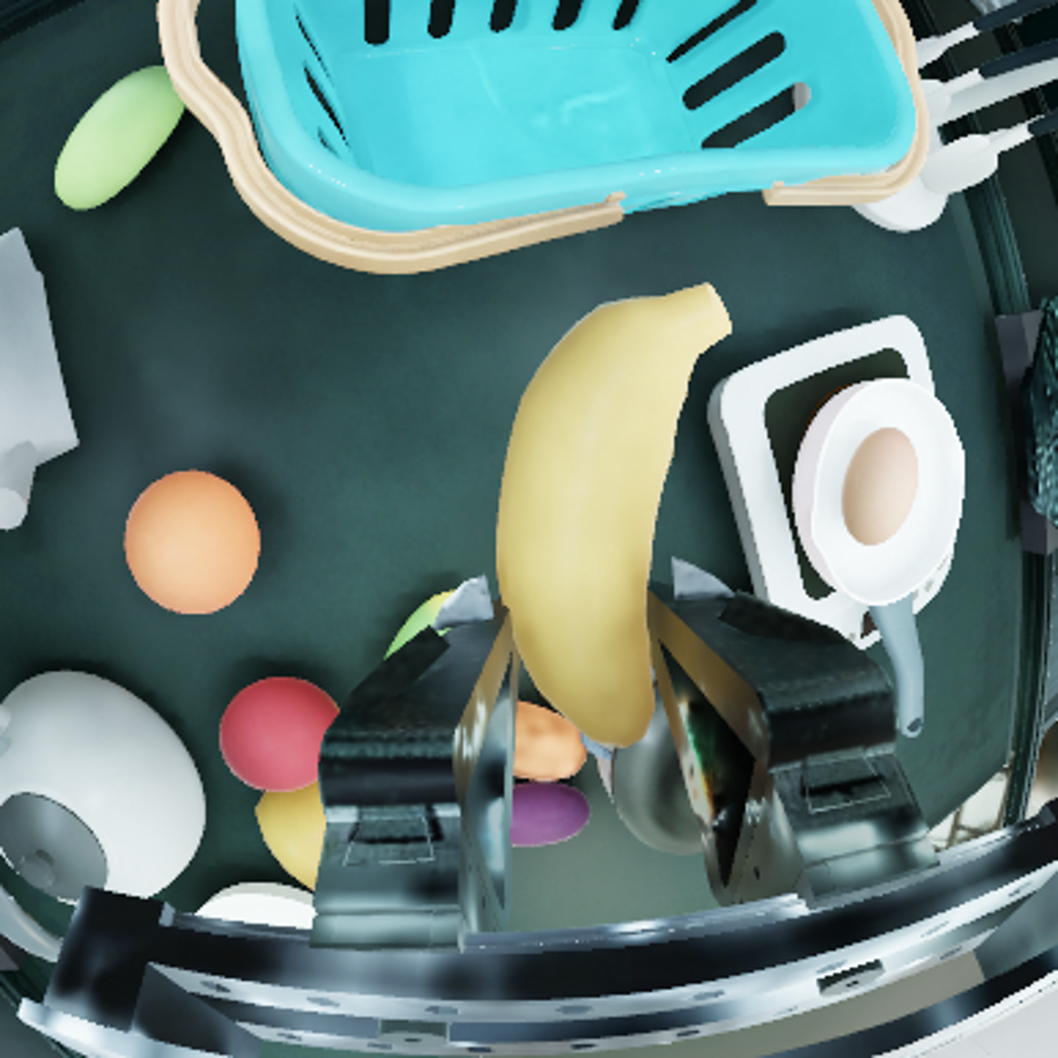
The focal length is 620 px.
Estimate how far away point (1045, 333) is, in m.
0.325
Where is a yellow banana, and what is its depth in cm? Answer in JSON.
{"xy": [582, 494], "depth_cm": 11.2}
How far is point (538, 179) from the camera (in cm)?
14.3
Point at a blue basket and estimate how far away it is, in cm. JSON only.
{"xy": [530, 163], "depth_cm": 26.3}
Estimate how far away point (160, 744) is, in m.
0.236
